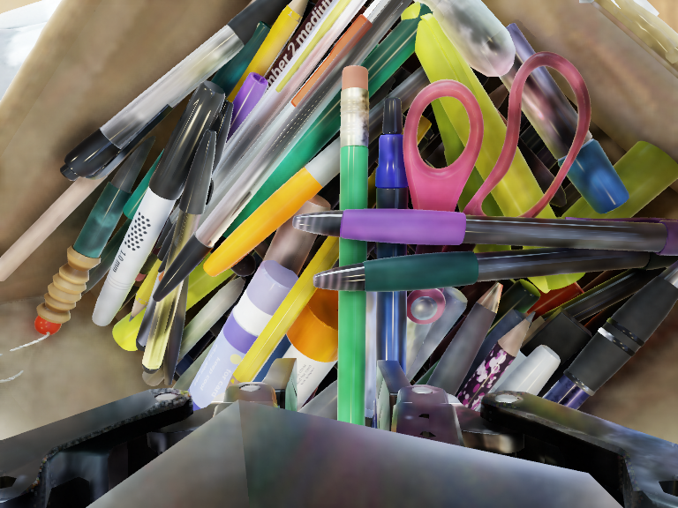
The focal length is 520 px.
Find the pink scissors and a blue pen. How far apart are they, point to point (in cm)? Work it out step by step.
Pink scissors: at (423, 191), depth ≈ 16.9 cm
Blue pen: at (391, 170), depth ≈ 16.9 cm
Offset in the image plane ≈ 1.2 cm
Depth offset = 16.9 − 16.9 = 0.0 cm
Straight-line distance = √(offset in the image plane² + depth offset²) = √(1.2² + 0.0²) = 1.2 cm
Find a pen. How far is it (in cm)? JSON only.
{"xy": [174, 86], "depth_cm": 18.9}
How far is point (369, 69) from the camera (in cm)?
18.2
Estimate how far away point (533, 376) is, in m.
0.17
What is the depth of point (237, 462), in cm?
2.9
